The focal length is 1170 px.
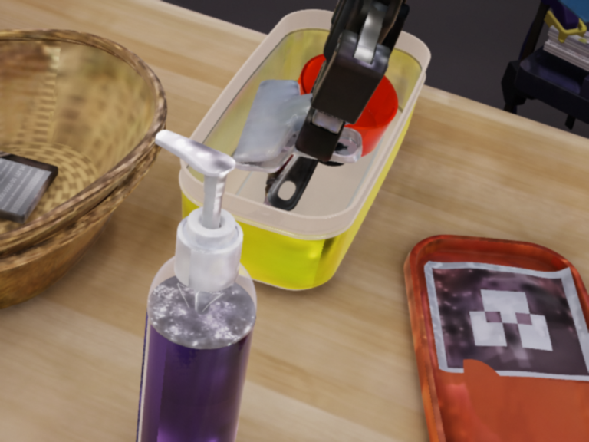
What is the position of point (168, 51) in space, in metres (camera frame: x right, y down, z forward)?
(-0.099, -0.133, 0.919)

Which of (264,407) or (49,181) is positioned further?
(49,181)

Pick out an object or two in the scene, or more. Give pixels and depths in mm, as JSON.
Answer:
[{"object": "purple pump bottle", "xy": [192, 403], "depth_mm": 510}]

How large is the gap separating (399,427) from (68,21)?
0.464 m

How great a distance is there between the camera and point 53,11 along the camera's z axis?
0.944 m

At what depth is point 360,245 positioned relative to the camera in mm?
764

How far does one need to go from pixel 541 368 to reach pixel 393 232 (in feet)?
0.469

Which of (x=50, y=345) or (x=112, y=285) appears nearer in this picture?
(x=50, y=345)

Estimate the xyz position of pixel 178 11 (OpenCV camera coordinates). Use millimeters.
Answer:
(-96, -174, 971)

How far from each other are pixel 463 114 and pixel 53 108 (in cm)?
32.0

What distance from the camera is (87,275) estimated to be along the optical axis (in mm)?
708

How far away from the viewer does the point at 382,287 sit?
2.413ft

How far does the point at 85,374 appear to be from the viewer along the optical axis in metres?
0.646

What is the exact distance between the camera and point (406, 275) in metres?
0.736

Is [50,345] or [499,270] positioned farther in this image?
[499,270]

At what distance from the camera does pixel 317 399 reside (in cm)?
65.5

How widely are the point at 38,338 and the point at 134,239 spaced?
0.340ft

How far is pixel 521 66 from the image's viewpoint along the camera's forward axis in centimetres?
118.7
